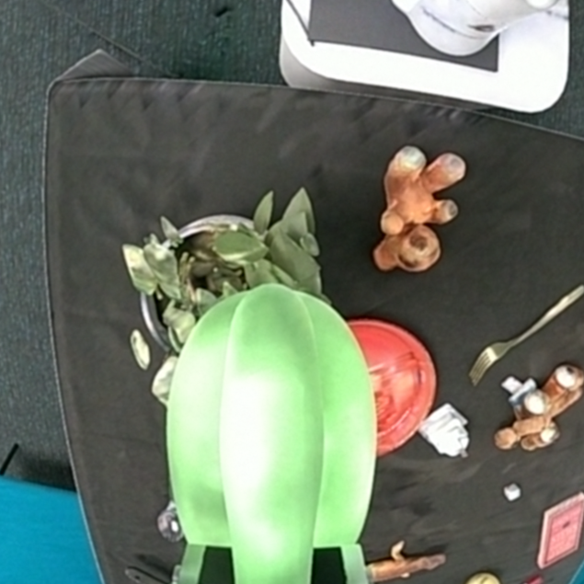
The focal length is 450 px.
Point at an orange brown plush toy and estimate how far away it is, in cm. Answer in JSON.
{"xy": [406, 250], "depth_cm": 44.9}
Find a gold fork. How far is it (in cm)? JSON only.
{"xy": [501, 348], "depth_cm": 52.1}
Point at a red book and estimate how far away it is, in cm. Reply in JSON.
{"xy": [566, 527], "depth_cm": 59.3}
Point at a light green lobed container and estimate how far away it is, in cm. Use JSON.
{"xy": [281, 416], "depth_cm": 7.5}
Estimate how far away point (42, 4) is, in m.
0.918
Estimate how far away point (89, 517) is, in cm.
55.9
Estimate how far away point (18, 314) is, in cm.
106.9
